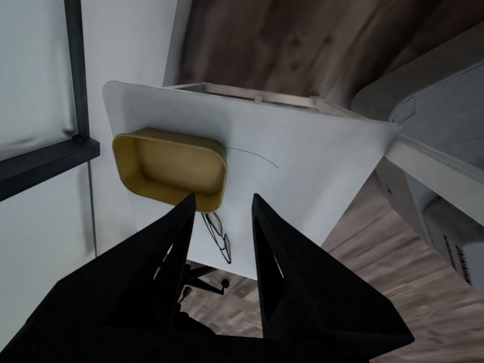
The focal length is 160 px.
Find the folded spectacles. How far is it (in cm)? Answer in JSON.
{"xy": [212, 218], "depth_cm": 30.1}
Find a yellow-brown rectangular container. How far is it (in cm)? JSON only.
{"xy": [169, 165], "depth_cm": 28.0}
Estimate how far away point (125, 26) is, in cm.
51.8
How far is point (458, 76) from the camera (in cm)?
28.9
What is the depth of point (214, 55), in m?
0.571
